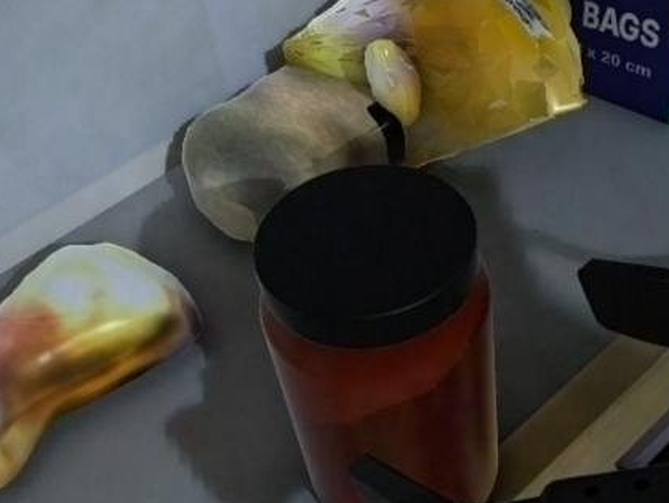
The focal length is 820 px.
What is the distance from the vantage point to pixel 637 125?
1.472 ft

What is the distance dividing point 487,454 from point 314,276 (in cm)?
10.1

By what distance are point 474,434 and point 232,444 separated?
4.51 inches

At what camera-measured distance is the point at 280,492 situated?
0.32 metres

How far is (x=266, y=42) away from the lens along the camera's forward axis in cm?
48.4

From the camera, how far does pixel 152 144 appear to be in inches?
18.24

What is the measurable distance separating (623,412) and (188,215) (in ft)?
0.79

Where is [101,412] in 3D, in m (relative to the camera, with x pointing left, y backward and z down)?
(0.104, -0.359, 0.072)

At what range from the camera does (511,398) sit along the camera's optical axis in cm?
33.8

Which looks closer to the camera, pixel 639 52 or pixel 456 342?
pixel 456 342

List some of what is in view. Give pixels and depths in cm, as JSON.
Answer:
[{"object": "yellow bag", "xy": [405, 31], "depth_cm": 40.1}]

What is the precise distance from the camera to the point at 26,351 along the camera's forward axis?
13.16 inches

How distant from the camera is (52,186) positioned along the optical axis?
1.415ft

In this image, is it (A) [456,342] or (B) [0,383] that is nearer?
(A) [456,342]

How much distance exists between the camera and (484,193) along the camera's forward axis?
0.43 m

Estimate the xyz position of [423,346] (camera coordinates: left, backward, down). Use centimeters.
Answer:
(-2.4, -22.9, 2.6)

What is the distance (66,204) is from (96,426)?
143mm

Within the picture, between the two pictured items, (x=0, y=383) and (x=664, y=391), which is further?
(x=664, y=391)
